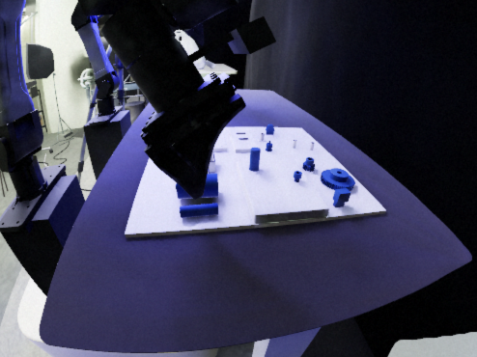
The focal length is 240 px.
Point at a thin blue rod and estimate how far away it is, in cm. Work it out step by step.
Position in the image: (192, 210)
Edge pixels: (179, 212), (218, 208)
Apparent span = sqrt((218 - 179)**2 + (212 - 208)**2) = 39 px
Real span ~ 4.9 cm
Distance = focal length * real span / apparent span = 240 * 4.9 / 39 = 30.2 cm
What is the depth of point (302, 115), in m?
0.80
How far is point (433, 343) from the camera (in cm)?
35.0
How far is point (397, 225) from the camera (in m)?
0.34
